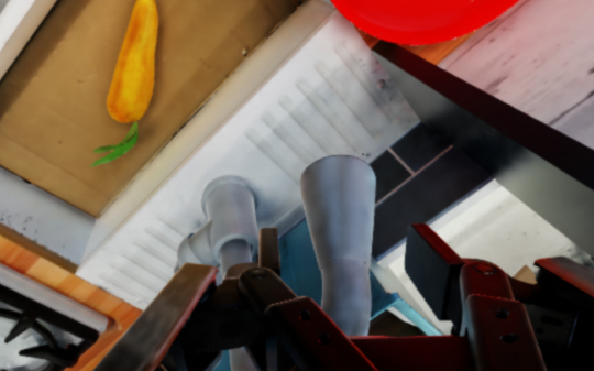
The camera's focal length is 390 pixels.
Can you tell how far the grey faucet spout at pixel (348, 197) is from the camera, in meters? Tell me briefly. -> Roughly 0.177m from the viewpoint.
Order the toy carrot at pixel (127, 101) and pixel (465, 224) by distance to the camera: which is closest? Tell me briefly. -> It's the toy carrot at pixel (127, 101).
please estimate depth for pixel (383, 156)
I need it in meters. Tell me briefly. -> It's 0.349m away.
